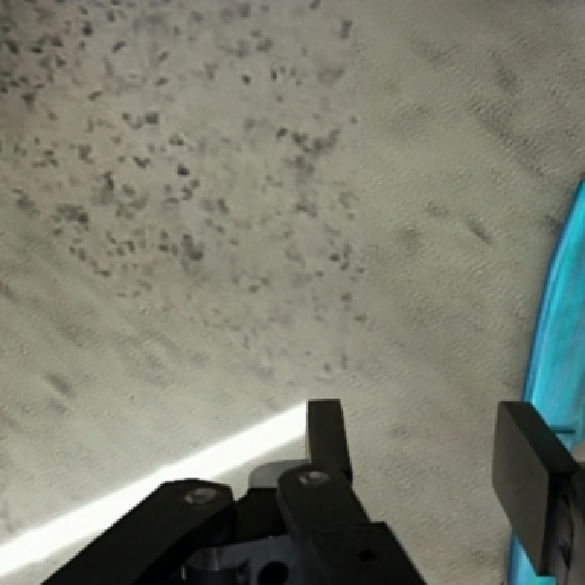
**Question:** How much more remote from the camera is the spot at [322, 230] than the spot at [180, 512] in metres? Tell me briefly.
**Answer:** 0.148 meters behind.

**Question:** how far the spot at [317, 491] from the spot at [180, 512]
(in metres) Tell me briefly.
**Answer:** I'd say 0.022 meters.

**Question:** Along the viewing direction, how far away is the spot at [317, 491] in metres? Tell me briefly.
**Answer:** 0.118 meters.

